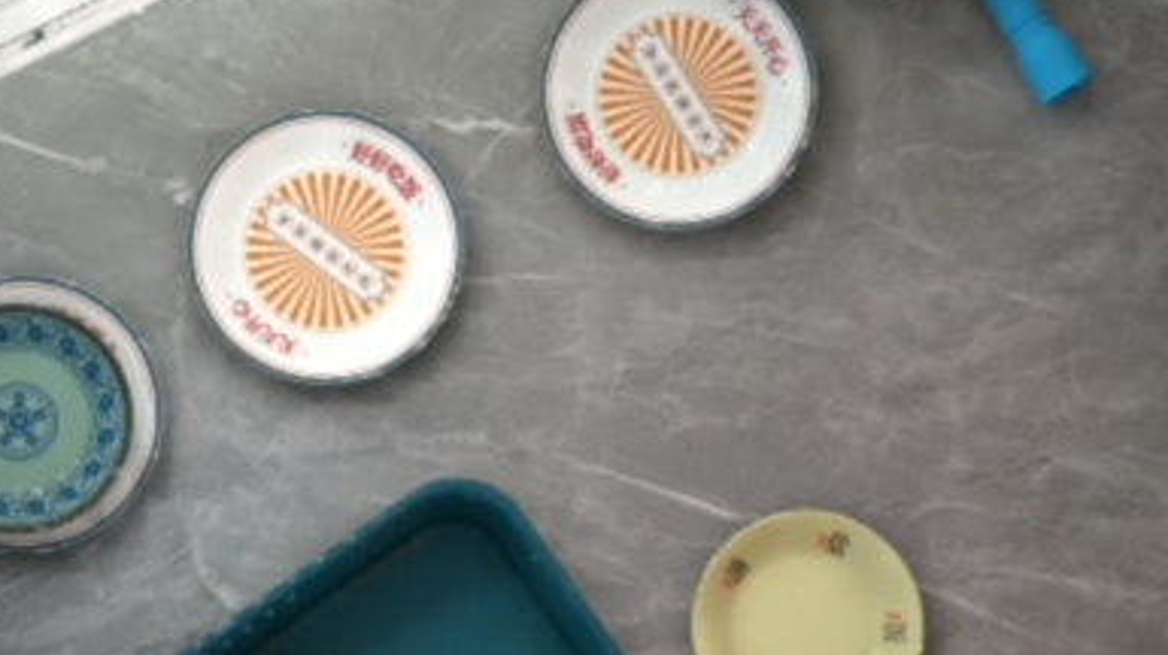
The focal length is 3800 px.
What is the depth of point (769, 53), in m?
2.443
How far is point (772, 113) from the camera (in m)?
2.443
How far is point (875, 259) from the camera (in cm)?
245.7
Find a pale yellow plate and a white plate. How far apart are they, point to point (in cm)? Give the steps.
Pale yellow plate: pixel (781, 623), depth ≈ 243.3 cm
White plate: pixel (671, 59), depth ≈ 245.1 cm
Difference in the image plane ≈ 37.0 cm
Depth difference = 245.1 − 243.3 = 1.8 cm
Distance = √(difference in the image plane² + depth difference²) = √(37.0² + 1.8²) = 37.0 cm
